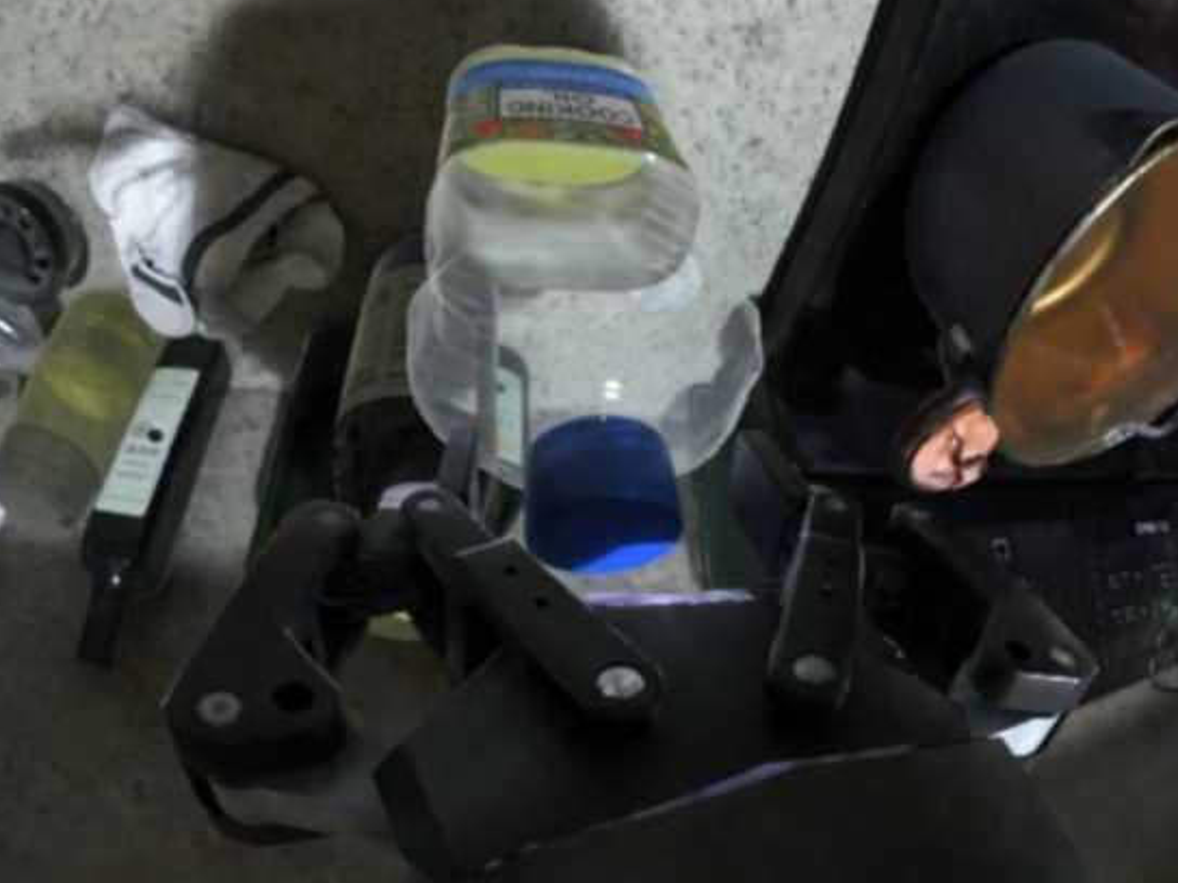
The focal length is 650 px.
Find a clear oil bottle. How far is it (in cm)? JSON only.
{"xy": [592, 217], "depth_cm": 20.8}
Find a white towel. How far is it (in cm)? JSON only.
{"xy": [193, 217], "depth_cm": 34.3}
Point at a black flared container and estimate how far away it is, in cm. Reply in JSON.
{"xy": [42, 230], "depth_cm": 33.7}
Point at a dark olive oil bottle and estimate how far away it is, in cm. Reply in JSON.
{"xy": [180, 377], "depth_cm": 45.2}
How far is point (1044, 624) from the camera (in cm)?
7.6
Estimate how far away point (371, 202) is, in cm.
40.1
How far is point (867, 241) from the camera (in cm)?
36.1
